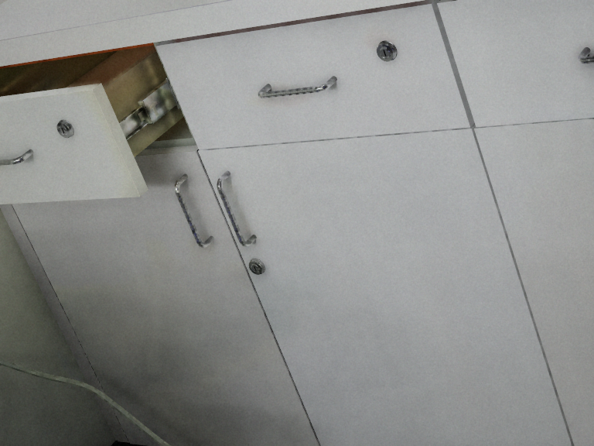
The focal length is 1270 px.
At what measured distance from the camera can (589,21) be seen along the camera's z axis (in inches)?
51.81

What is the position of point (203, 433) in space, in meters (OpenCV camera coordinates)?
(-0.154, 0.345, 2.076)

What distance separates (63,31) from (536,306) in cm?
72.0

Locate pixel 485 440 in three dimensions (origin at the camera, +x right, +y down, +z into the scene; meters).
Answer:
(0.258, 0.298, 1.735)

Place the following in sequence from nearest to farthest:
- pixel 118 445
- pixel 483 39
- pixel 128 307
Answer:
pixel 483 39
pixel 128 307
pixel 118 445

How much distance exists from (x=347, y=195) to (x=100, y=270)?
1.732 feet

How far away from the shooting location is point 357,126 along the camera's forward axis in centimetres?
155.5

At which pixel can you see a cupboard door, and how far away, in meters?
[367, 317], 1.726 meters

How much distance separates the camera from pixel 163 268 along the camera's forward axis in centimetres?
190.0

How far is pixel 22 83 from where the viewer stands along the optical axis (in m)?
1.983

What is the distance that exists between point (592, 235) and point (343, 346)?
1.488ft

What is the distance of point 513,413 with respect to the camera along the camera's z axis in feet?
5.507

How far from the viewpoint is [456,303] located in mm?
1627

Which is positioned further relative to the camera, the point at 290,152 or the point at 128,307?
the point at 128,307

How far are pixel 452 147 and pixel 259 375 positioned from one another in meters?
0.581

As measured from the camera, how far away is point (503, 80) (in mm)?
1409

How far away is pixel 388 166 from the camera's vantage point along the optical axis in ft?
5.130

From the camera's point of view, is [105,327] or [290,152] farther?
[105,327]
